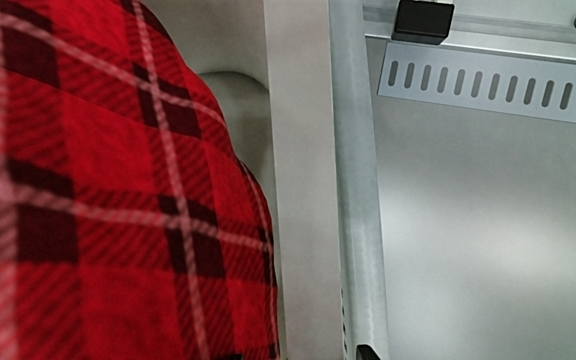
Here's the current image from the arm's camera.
**Question:** Ranking the point at (202, 18) and the point at (115, 14) by distance from the camera, which comes out farther?
**Answer:** point at (202, 18)

**Question:** Tell me how far into the scene the point at (442, 36) sits, measured from the camera. Use mm. Leave out the unit.
**Answer:** 211

**Question:** i need the depth for the point at (55, 210)
Use mm. Leave out the unit.
**Answer:** 73

**Question:** Straight-line distance, the point at (115, 14) to the point at (52, 138) in mm? Leave out the unit.
**Answer:** 47

